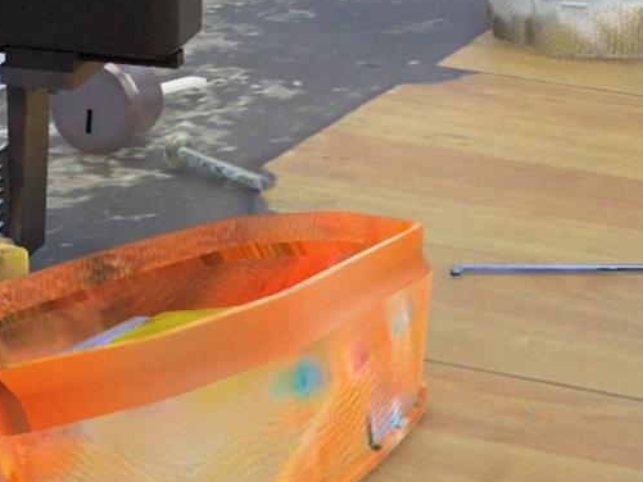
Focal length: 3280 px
Which has the larger depth value, the spot at pixel <170, 54> or the spot at pixel <152, 76>? The spot at pixel <152, 76>.
does the camera sit more than 50 cm from the screw at <176, 145> Yes.
does the spot at pixel <257, 342> sit closer to the lens than the translucent compartment organizer at <538, 4> does Yes.
Checking: how far is the spot at pixel <126, 28> from my camera right now? Answer in centimetres. 104.3 cm.
How far is it from the spot at pixel <234, 282> over to the translucent compartment organizer at <538, 4>? Answer in centimetres. 37.0 cm.
Camera-to-spot at pixel <39, 333> range? Answer in centimetres. 100.1 cm.
What distance is the spot at pixel <120, 16> from the camera at? Answer in centimetres. 104.3 cm.
From this vantage point, how far off is the spot at pixel <234, 282>? Answer in centimetres. 102.9 cm.
